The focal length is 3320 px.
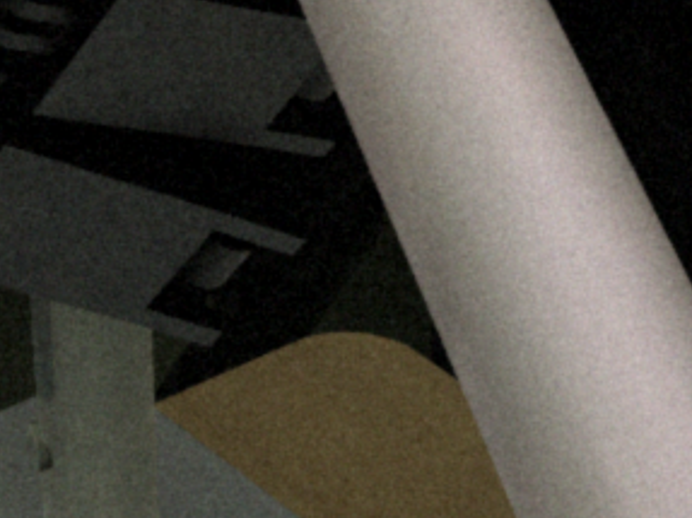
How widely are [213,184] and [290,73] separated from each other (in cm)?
2.0

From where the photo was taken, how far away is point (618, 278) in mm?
304

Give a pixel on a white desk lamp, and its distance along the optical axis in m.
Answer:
(579, 430), 0.294 m

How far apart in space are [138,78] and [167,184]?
0.068 feet

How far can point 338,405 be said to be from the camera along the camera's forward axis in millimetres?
982

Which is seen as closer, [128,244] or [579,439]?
[579,439]

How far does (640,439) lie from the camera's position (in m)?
0.291

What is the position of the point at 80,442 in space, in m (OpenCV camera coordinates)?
(-0.048, 0.033, 0.605)

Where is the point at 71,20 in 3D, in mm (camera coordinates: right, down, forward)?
(-37, -32, 447)

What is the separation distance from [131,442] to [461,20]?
0.947ft

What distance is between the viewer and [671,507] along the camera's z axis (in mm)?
285

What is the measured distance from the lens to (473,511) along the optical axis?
94.0 cm

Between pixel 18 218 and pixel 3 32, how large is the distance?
0.108 feet

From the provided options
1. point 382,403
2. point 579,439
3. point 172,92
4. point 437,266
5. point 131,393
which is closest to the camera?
point 579,439

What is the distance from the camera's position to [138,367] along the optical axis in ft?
1.967

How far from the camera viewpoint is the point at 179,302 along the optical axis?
19.43 inches

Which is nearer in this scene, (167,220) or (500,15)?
(500,15)

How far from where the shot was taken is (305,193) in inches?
19.46
